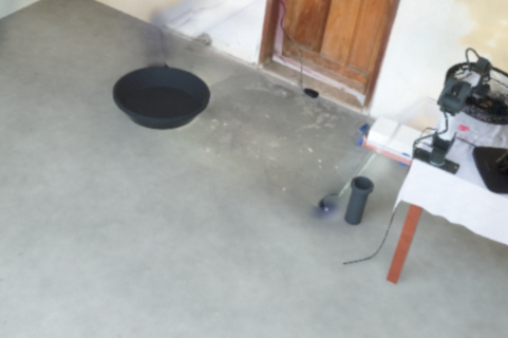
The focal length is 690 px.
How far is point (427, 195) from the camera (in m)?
3.006
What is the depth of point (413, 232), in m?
3.198
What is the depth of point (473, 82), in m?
2.787
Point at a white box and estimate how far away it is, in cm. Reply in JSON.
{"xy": [390, 132], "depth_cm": 413.0}
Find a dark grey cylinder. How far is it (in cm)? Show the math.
Pixel: (364, 188)
Opposite edges: (354, 224), (363, 176)
Apparent span = √((363 − 354)² + (224 − 176)²) = 49 px
True span ≈ 27.3 cm
Depth = focal length × true span / apparent span = 690 × 27.3 / 49 = 384.4 cm
